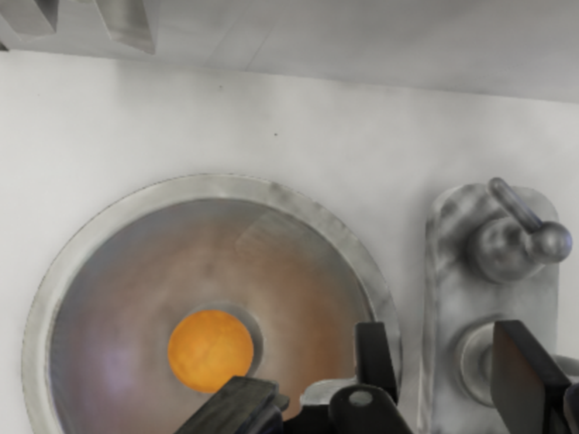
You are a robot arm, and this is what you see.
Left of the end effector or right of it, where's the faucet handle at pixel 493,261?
right
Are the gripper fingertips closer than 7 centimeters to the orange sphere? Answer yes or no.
No
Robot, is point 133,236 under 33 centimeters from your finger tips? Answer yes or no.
Yes
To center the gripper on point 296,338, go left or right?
left
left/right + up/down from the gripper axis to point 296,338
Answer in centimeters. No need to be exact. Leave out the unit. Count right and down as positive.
-4, 7
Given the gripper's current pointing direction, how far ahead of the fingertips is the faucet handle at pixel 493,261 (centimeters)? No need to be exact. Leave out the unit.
11
